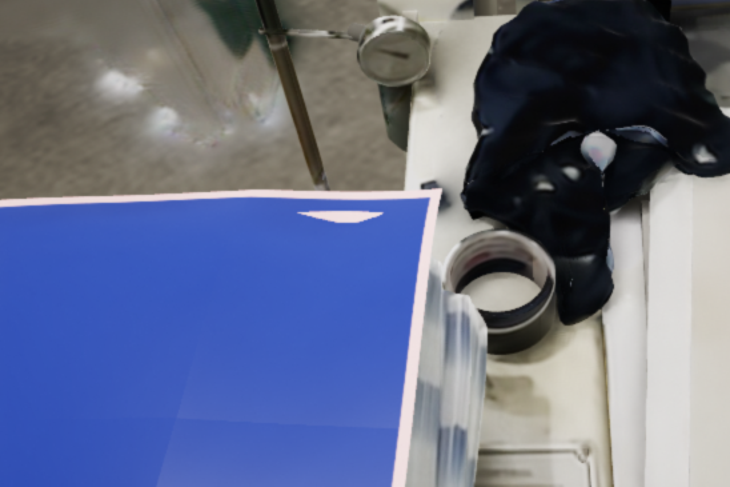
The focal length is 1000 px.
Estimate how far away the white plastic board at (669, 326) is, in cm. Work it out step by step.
Actual size ≈ 3.2 cm
Opposite edges: (647, 326), (691, 327)
Apparent size = √((691 − 647)² + (327 − 326)²) = 44 px
Depth = focal length × actual size / apparent size = 1000 × 3.2 / 44 = 72.7 cm
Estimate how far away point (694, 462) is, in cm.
66.5
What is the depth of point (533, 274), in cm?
80.2
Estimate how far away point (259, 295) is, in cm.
55.4
